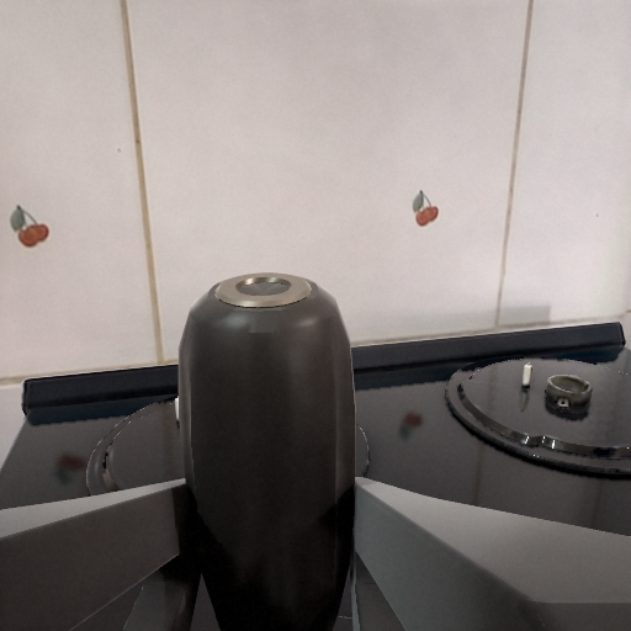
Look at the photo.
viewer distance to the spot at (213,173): 45.4 cm
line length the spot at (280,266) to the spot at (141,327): 13.3 cm
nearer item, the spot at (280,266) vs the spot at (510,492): the spot at (510,492)
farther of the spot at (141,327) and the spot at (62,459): the spot at (141,327)
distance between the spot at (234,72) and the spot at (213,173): 8.0 cm
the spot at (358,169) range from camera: 48.3 cm
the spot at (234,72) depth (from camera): 43.4 cm
